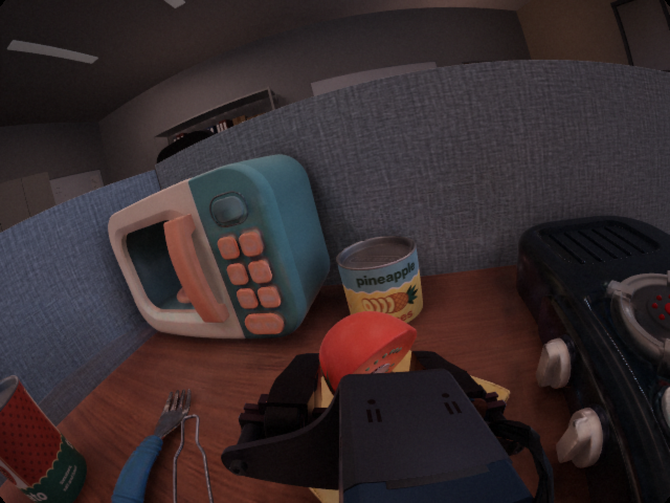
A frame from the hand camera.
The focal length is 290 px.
Question: Quick one: depth of the spot at pixel (155, 491)?
A) 825 millimetres
B) 205 millimetres
C) 102 millimetres
D) 411 millimetres
Answer: C

Question: What depth would a depth sensor at the camera report for the blue fork near (132, 489)?
A) 63 millimetres
B) 178 millimetres
C) 89 millimetres
D) 126 millimetres
Answer: C

Question: the depth at the spot at pixel (316, 269)?
A) 80 millimetres
B) 471 millimetres
C) 261 millimetres
D) 144 millimetres
Answer: C

Question: How far apart, point to point, are the spot at pixel (121, 436) and the spot at pixel (281, 291)?
A) 181 millimetres
B) 87 millimetres
Answer: A

